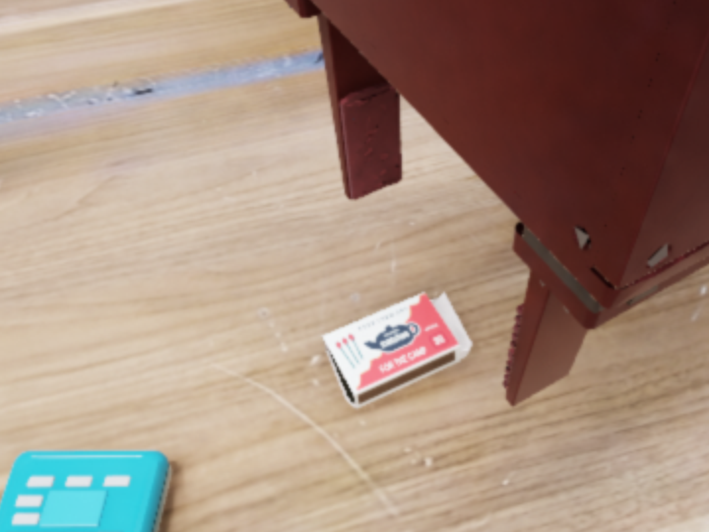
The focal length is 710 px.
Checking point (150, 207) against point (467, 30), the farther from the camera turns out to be point (150, 207).
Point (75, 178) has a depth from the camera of 42.8 cm.
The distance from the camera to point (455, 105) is 14.1 cm.
